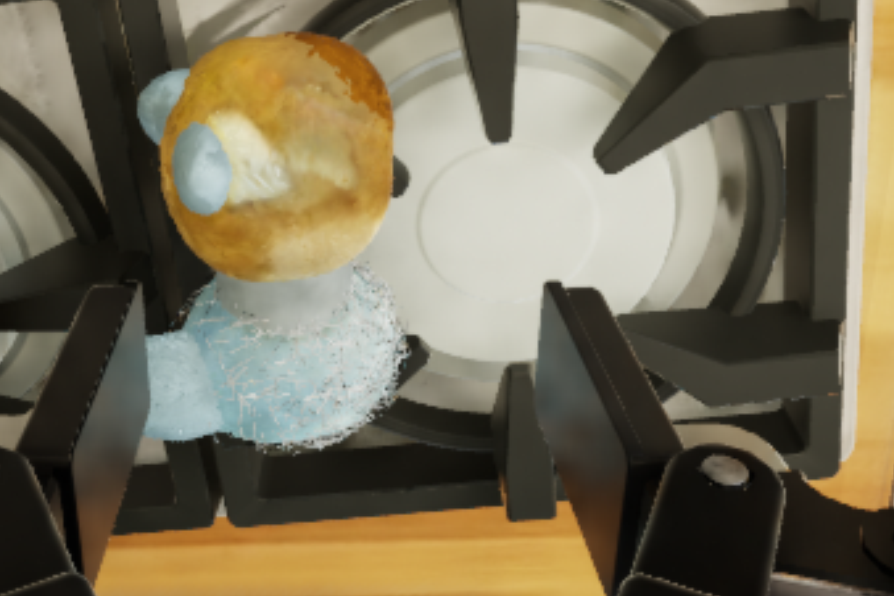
Prompt: How far is the blue-orange plush toy at <257, 362> beyond where the jaws currently end, along the gripper axis?
Options: 6.3 cm | 4.0 cm | 2.6 cm | 9.7 cm
Response: 2.6 cm

Prompt: How far is pixel <892, 204> beyond where the jaws currently end, along the gripper axis?
Options: 4.5 cm | 9.1 cm | 37.0 cm | 18.3 cm
Response: 9.1 cm

Prompt: Camera view: the blue-orange plush toy at <257, 362> left or right of the gripper?
Options: right | left
Response: left

Prompt: What lateral offset do the fingertips have to make up to be aligned with pixel <892, 204>?
Options: 12.2 cm to the right | 12.2 cm to the left
Response: 12.2 cm to the right

